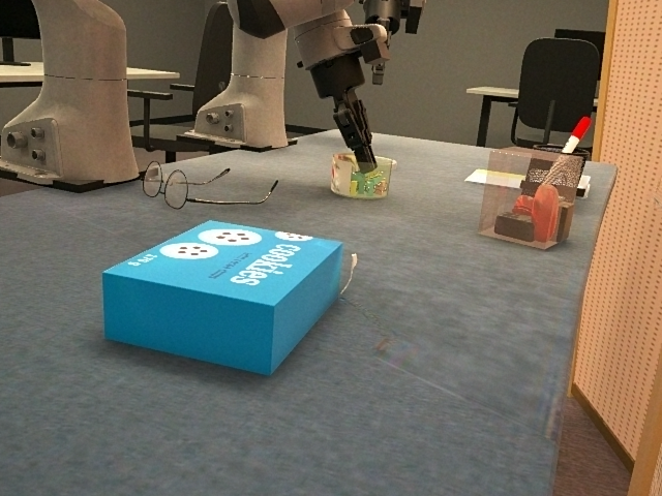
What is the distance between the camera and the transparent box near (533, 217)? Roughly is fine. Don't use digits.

eighty-one centimetres

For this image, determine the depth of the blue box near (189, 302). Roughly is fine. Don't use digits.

forty-five centimetres

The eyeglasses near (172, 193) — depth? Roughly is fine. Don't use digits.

eighty-six centimetres

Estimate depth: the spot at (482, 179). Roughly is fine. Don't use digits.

one hundred twenty-one centimetres

